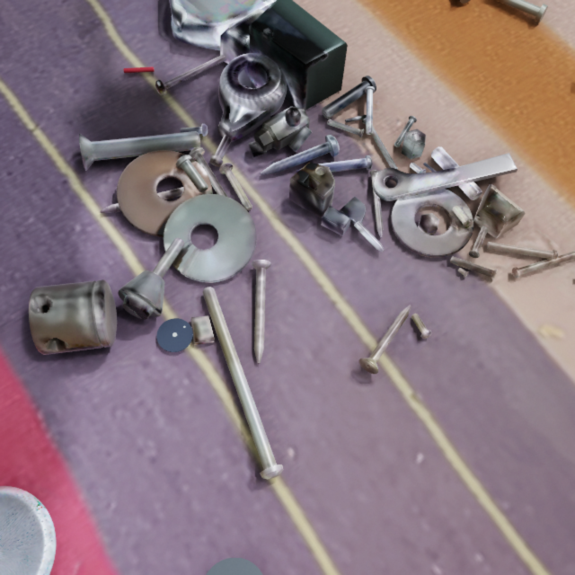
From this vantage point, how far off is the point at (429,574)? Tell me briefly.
About 0.160m from the camera.
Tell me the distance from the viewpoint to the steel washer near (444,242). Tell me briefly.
0.198m.
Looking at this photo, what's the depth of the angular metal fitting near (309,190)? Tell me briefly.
That's 0.194m.
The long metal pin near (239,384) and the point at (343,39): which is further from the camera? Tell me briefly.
the point at (343,39)
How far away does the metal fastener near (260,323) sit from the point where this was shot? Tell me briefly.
0.184m or so.
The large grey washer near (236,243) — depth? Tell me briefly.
The camera is 0.195m from the large grey washer near (236,243).
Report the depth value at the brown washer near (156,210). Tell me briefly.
0.198m from the camera.
